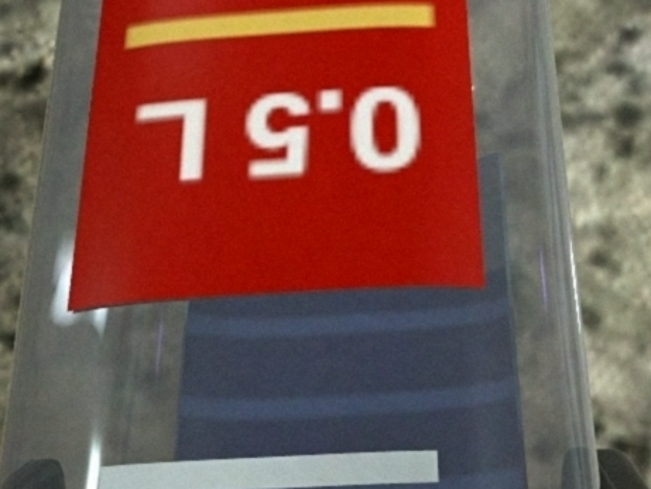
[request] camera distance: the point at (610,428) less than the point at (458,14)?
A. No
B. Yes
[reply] A
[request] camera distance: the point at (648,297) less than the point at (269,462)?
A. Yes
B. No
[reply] B
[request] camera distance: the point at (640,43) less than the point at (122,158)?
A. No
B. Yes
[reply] A
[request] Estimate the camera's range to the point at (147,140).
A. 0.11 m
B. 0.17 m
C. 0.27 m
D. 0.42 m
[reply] A
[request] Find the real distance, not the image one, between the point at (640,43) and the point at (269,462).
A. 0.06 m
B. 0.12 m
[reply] B
